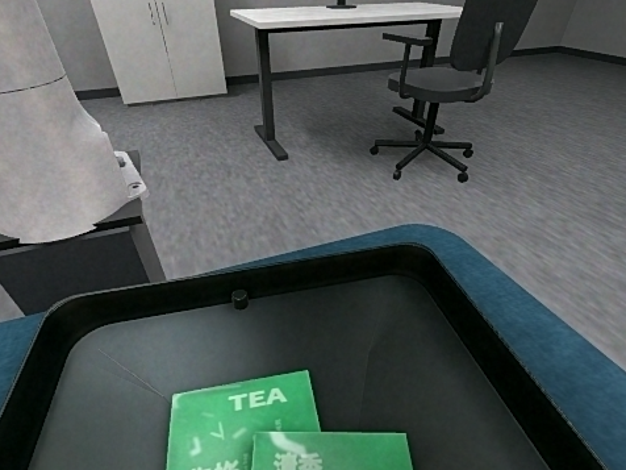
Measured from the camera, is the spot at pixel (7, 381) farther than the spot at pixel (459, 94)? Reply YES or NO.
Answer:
NO
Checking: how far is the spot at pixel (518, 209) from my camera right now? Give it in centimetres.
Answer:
180.1
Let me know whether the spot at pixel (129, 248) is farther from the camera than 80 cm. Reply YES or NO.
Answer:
NO
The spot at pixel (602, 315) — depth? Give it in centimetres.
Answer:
123.1
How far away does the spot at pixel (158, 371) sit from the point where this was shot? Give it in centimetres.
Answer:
24.1
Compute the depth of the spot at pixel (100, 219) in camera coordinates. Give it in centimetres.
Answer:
39.2
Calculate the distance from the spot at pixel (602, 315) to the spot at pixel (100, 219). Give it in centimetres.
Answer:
153.8
